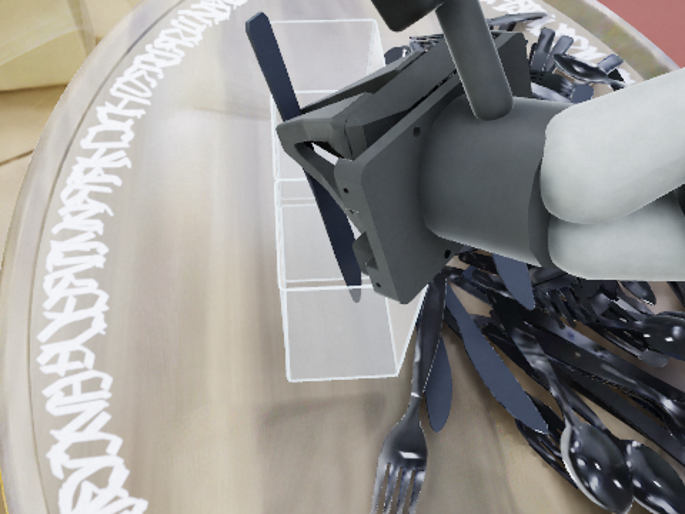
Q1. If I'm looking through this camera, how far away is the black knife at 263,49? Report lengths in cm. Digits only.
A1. 30.4

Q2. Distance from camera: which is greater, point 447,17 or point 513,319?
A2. point 513,319

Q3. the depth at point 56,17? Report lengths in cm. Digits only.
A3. 105.4

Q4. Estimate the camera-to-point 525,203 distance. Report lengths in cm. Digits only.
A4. 22.3

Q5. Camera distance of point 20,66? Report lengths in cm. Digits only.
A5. 109.7

